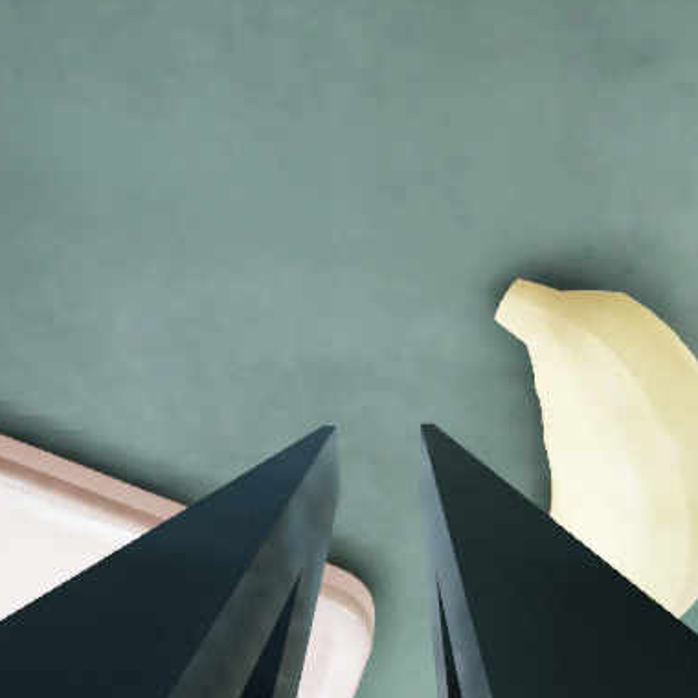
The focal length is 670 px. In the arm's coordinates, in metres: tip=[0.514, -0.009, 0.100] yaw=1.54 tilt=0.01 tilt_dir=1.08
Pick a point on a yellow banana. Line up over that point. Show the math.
Yellow banana: at (597, 364)
Where the gripper would land: (394, 275)
Gap right in the image ~ 0.039 m
Gap up in the image ~ -0.008 m
Image right, in the arm's axes = (cos(yaw), sin(yaw)) = (cos(1.54), sin(1.54)) = (0.031, 1.000)
Image up, in the arm's axes = (-sin(yaw), cos(yaw)) = (-1.000, 0.031)
Move = gap right * image right + gap up * image up = 0.039 * (0.031, 1.000) + (-0.008) * (-1.000, 0.031) = (0.009, 0.039) m
New position = tip + move = (0.514, -0.009) + (0.009, 0.039) = (0.523, 0.030) m
Distance to move = sqrt(0.009**2 + 0.039**2) = 0.040 m
Already lined up (within 0.02 m)? 0.040 >= 0.02, so no
